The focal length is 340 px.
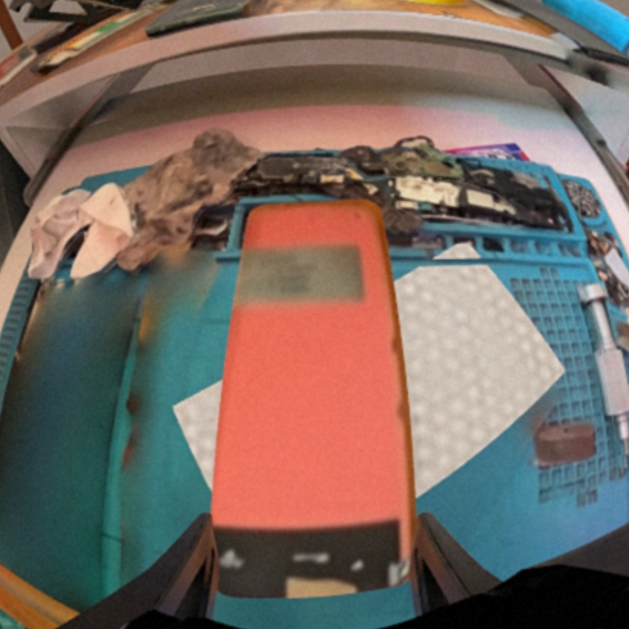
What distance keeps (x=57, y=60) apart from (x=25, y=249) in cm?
16.8

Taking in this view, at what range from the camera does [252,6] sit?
15.7 cm

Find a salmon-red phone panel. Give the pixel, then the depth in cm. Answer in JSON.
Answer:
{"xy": [332, 465], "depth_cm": 10.8}

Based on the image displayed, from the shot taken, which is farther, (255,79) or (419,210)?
(255,79)

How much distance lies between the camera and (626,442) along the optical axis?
0.11 meters

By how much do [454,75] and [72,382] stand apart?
1.443ft

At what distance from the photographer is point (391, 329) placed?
127 mm

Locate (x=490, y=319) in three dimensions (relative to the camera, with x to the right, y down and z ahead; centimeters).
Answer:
(9.0, 0.4, 15.8)

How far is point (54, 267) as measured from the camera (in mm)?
194

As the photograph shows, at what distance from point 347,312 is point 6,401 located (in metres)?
0.23

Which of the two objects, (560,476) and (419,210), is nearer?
(560,476)

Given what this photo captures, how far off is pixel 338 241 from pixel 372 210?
2.4cm

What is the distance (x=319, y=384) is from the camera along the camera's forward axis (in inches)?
4.67

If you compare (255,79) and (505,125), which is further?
(255,79)

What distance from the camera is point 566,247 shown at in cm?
17.8

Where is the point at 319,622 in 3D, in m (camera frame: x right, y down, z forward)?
(0.003, 0.136, 0.107)

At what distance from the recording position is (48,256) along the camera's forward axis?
7.56 inches

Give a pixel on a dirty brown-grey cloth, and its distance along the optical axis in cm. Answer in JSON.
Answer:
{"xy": [192, 180], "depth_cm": 20.1}

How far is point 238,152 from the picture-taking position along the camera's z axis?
213 millimetres
